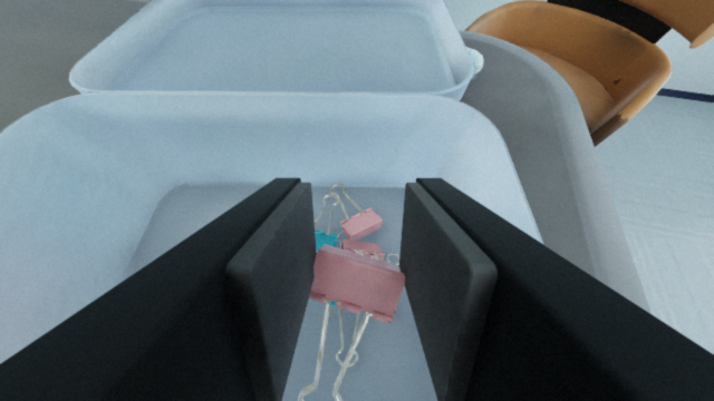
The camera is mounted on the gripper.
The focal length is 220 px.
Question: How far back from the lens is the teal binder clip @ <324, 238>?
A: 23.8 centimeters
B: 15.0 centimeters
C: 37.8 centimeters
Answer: B: 15.0 centimeters

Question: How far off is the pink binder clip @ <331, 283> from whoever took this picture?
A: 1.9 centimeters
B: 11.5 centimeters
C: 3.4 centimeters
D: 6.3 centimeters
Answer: D: 6.3 centimeters

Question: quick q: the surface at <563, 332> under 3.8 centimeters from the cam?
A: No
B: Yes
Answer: B: Yes

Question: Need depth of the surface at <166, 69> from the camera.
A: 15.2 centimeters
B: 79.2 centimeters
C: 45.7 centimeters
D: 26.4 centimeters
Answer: A: 15.2 centimeters

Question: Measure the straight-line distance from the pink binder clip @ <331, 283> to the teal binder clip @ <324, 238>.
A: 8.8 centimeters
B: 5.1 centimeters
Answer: A: 8.8 centimeters

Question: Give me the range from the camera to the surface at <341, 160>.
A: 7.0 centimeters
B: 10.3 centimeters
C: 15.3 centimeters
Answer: C: 15.3 centimeters

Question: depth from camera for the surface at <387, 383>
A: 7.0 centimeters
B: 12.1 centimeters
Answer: B: 12.1 centimeters

